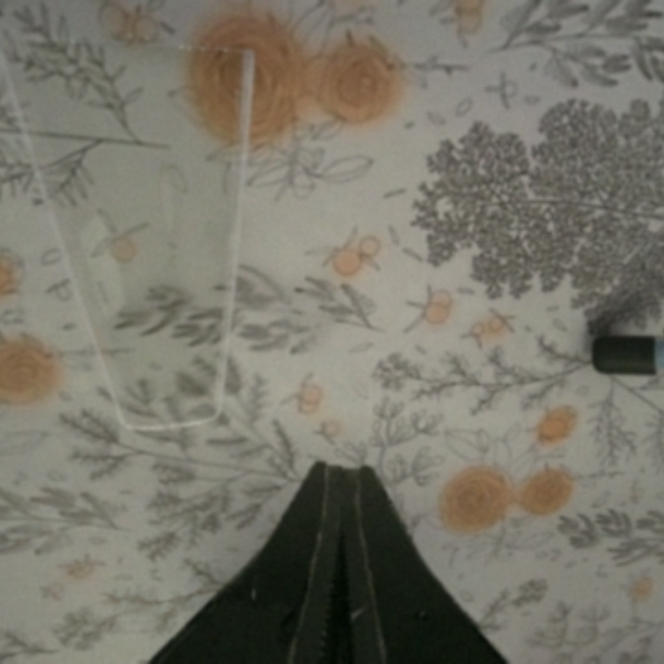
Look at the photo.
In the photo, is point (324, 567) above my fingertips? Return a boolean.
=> False.
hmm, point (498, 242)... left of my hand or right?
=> Right.
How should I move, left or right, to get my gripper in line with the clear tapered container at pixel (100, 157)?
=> Left.
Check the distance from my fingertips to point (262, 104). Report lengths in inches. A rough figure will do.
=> 6 inches.
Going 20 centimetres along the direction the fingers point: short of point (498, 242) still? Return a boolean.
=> False
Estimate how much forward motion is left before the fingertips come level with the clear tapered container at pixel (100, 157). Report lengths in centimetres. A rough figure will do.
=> 11 centimetres.
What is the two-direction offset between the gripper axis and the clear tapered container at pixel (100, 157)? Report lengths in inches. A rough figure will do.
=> Left by 3 inches; up by 2 inches.
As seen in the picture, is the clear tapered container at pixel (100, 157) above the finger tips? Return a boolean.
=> True.
